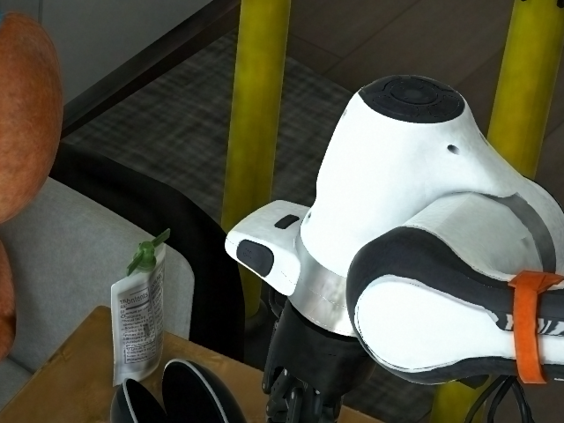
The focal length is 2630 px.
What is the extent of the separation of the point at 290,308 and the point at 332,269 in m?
0.067

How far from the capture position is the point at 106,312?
228.6 cm

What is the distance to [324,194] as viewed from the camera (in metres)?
1.763

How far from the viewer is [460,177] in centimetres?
172.6

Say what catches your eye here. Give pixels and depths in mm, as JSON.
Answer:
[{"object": "pouch", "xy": [147, 327], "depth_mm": 2190}]

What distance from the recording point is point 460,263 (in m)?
1.644

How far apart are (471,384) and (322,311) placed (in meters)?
0.123

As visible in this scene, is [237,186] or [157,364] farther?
[237,186]

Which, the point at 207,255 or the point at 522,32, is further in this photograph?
the point at 207,255

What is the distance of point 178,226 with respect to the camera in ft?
10.557

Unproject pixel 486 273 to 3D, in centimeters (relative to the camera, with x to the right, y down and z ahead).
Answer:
(12.8, 3.9, 164.4)

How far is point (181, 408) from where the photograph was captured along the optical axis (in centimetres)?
218.3

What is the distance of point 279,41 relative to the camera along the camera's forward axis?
3.360 meters

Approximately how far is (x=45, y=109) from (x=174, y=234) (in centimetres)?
45.2

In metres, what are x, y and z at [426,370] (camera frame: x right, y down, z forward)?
(0.092, 0.101, 1.664)

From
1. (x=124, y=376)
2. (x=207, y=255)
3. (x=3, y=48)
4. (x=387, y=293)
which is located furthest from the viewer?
(x=207, y=255)

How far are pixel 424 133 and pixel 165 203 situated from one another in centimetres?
151.0

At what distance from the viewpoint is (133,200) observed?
322.8cm
